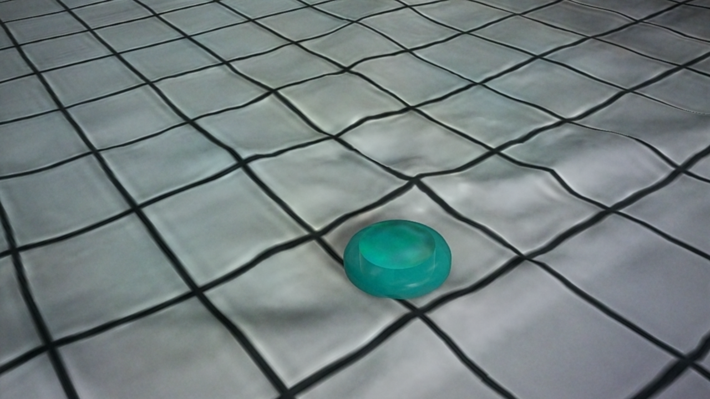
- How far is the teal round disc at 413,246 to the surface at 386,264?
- 0.9 centimeters
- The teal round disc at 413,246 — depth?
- 16.5 centimeters
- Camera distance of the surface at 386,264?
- 16.1 centimeters
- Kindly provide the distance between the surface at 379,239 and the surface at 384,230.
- 0.4 centimeters
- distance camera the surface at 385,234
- 17.0 centimeters
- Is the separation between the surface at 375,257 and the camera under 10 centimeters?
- no
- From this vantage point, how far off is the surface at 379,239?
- 16.8 centimeters
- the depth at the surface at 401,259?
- 16.2 centimeters
